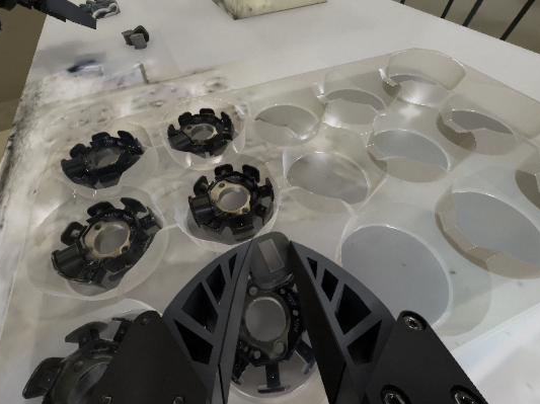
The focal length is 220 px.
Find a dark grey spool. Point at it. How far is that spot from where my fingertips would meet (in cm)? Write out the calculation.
Where the fingertips would meet: at (270, 257), depth ≈ 12.9 cm
Dark grey spool: at (264, 276), depth ≈ 11.7 cm
Ahead = object depth - fingertip depth = 11.7 - 12.9 = -1.2 cm
Right of the fingertips ≈ -0.3 cm
Down from the fingertips ≈ 0.8 cm
Straight-line distance = √(ahead² + right² + down²) = √((-1.2)² + (-0.3)² + 0.8²) = 1.5 cm
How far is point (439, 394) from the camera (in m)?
0.05
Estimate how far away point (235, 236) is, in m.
0.20
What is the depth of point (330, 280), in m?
0.09
